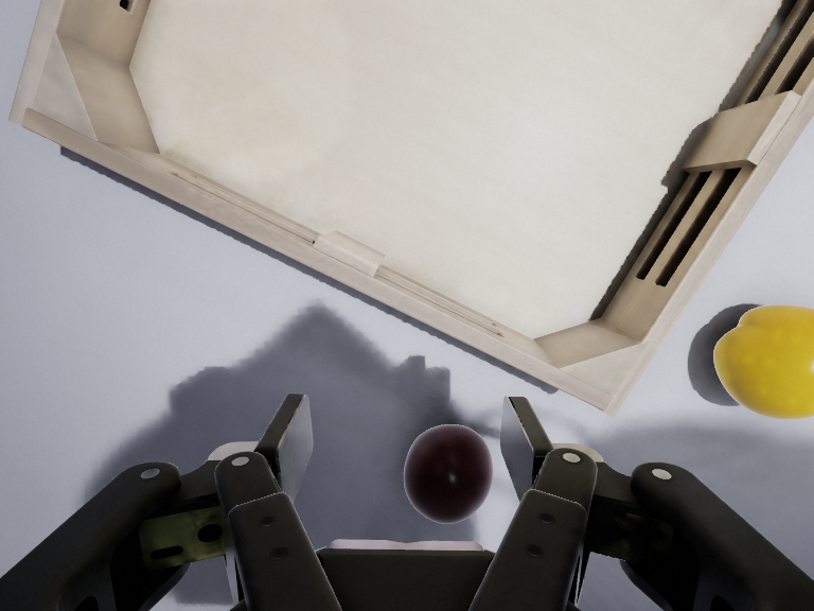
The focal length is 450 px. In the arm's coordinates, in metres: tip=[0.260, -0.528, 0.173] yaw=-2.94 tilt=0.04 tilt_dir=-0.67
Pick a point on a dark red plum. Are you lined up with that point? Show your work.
Dark red plum: at (453, 469)
Where the gripper would land: (410, 333)
Gap right in the image ≈ 0.022 m
Gap up in the image ≈ -0.060 m
Image right, in the arm's axes = (cos(yaw), sin(yaw)) = (cos(-2.94), sin(-2.94)) = (-0.980, -0.200)
Image up, in the arm's axes = (-sin(yaw), cos(yaw)) = (0.200, -0.980)
Move = gap right × image right + gap up × image up = 0.022 × (-0.980, -0.200) + (-0.060) × (0.200, -0.980) = (-0.034, 0.054) m
Goal = tip + move = (0.260, -0.528) + (-0.034, 0.054) = (0.226, -0.474) m
Distance to move = √((-0.034)² + 0.054²) = 0.064 m
Lined up (within 0.02 m)? 0.064 ≥ 0.02, so no
